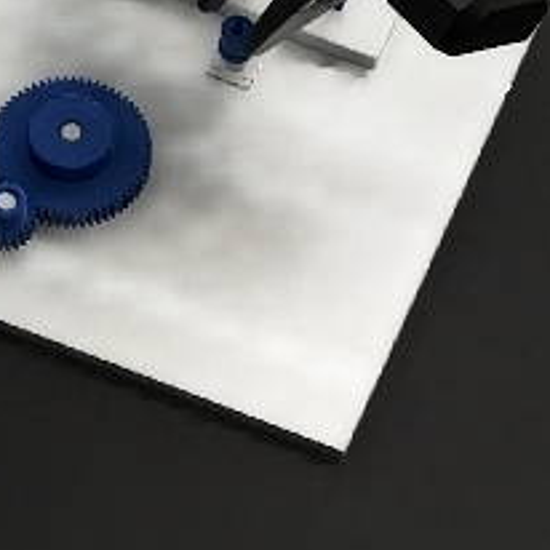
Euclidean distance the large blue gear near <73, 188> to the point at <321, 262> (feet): 0.3
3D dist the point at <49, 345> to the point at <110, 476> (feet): 0.2
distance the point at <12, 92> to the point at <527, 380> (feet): 0.8
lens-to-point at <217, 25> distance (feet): 6.8
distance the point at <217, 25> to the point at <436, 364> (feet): 0.5
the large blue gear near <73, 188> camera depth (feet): 6.6
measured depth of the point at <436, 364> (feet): 6.6
